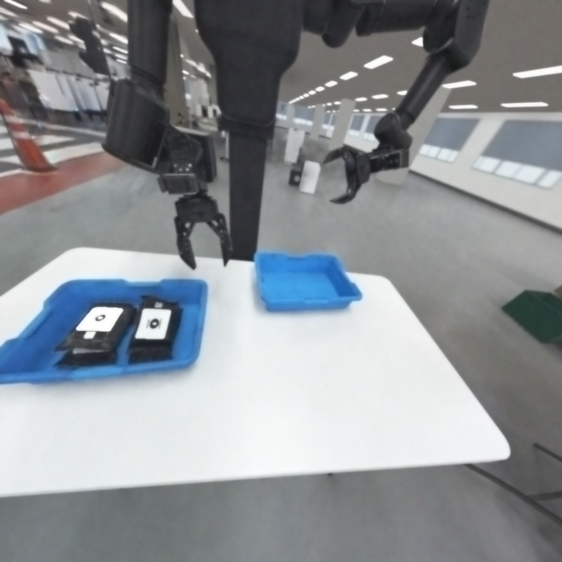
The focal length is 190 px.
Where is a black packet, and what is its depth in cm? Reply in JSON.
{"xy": [153, 324], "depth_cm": 41.7}
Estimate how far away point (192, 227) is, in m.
0.424
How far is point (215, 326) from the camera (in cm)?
51.3
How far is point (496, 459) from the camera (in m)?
0.389
